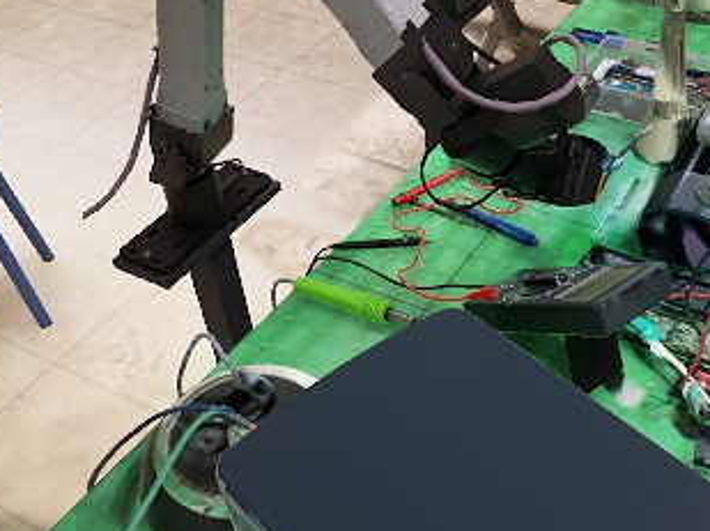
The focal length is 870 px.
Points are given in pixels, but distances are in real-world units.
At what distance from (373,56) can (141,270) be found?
383 mm

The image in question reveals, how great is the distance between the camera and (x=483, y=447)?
484mm

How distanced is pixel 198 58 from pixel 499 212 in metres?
0.38

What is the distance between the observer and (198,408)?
68.7 cm

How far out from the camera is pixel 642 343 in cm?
85.4

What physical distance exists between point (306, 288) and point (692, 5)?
1.715 ft

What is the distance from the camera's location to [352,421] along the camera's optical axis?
508 mm

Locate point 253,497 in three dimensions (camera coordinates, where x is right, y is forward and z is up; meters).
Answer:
(-0.056, 0.474, -0.128)

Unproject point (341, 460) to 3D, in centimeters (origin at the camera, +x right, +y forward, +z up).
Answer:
(-0.8, 48.7, -11.1)

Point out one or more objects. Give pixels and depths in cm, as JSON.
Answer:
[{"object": "black multimeter", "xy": [607, 297], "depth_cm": 71.3}]

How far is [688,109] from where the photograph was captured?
3.521 feet

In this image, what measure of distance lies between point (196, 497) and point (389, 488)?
0.27 meters

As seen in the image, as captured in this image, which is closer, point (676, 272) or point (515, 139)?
point (515, 139)

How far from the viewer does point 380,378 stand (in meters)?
0.53

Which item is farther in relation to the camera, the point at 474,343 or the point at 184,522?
the point at 184,522

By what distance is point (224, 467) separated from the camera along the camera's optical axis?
1.613 ft

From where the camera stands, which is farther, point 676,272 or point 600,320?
point 676,272

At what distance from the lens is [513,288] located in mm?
862
